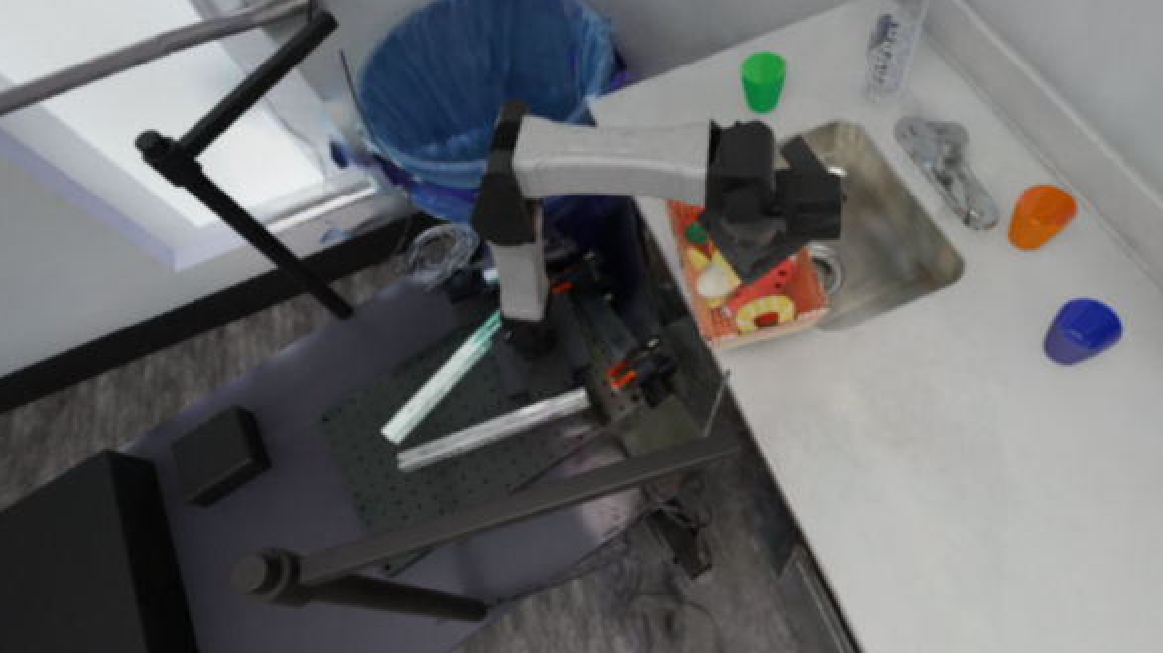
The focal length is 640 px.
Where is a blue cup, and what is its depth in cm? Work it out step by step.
Location: (1088, 332)
Endpoints: (1057, 310), (1100, 353)
Size in the image = √((1100 - 1057)² + (353 - 310)²) = 61 px
Actual size ≈ 7.9 cm
Distance from the camera = focal length × actual size / size in the image = 640 × 7.9 / 61 = 82.9 cm
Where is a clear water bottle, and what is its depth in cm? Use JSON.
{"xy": [890, 22], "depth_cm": 98.2}
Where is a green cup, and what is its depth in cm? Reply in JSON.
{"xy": [767, 86], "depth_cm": 108.2}
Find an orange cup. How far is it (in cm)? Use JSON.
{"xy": [1031, 217], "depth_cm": 97.6}
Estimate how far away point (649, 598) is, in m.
1.633
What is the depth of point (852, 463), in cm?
86.2
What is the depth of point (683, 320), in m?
1.974
